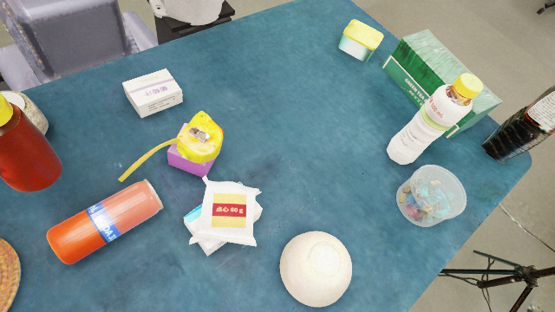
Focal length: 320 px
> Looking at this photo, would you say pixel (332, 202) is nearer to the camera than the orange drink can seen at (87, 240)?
nope
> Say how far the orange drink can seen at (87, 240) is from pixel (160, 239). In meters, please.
about 0.102 m
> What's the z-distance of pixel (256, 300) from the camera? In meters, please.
about 0.481 m
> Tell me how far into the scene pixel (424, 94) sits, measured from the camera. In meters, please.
about 0.741 m
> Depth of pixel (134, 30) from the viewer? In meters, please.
about 1.174 m
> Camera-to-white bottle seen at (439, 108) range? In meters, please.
about 0.530 m
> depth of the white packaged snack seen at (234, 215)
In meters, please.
about 0.472 m
